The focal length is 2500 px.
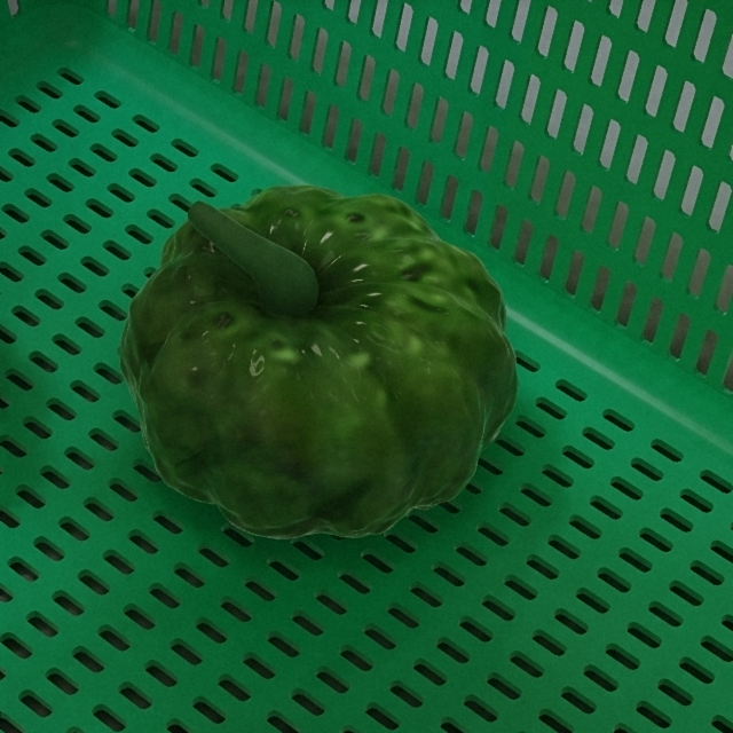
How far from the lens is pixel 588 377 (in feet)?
1.863

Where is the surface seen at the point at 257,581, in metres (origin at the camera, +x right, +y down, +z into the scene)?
(-0.023, 0.045, 0.527)

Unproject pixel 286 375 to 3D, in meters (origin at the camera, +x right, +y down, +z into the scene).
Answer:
(-0.016, 0.002, 0.498)

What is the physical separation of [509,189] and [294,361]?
9.5 cm

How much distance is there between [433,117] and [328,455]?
0.370 feet

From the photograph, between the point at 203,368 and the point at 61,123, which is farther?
the point at 61,123

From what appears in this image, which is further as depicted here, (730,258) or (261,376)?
(730,258)

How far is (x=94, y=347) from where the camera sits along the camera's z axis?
571mm

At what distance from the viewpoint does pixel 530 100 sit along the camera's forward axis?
64.1cm

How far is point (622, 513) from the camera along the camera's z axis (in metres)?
0.541

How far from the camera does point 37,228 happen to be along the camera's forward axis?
59.7cm

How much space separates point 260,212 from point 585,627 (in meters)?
0.111

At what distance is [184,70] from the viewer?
24.68 inches

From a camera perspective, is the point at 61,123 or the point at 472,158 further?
the point at 61,123

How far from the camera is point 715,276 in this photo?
0.543m

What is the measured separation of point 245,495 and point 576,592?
2.98 inches

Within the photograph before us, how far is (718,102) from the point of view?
25.27 inches
